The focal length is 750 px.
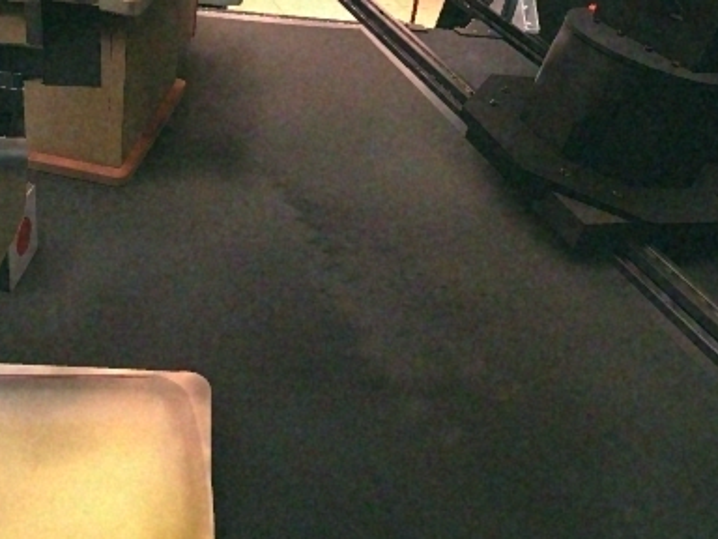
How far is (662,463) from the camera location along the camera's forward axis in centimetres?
34.0

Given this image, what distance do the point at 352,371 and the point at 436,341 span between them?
0.175 ft

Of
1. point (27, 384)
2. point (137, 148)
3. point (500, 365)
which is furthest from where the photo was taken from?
point (137, 148)

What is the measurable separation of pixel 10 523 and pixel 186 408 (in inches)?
2.80

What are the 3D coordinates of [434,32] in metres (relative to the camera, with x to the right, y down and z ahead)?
(0.081, -0.253, 0.798)

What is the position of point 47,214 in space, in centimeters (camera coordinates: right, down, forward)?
(-16.2, -2.9, 38.9)

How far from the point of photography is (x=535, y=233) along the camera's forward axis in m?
0.49

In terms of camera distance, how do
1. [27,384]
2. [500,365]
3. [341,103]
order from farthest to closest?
[341,103] > [500,365] > [27,384]

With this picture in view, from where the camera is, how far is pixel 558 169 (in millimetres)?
480

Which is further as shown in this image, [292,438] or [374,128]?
[374,128]

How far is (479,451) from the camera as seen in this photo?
320 mm

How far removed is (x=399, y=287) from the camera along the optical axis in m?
0.41

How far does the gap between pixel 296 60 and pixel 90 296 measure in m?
0.36

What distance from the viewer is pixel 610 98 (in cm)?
46.5

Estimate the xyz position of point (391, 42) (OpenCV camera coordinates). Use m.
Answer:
(0.032, -0.220, 0.721)

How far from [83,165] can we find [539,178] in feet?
0.89

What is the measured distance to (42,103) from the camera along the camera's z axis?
40.2cm

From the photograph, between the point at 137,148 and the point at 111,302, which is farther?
the point at 137,148

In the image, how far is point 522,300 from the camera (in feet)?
1.38

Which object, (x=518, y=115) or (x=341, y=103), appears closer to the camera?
(x=518, y=115)

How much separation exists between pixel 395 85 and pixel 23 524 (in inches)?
19.29

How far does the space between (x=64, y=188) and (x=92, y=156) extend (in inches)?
0.94

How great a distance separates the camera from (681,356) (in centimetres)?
40.7
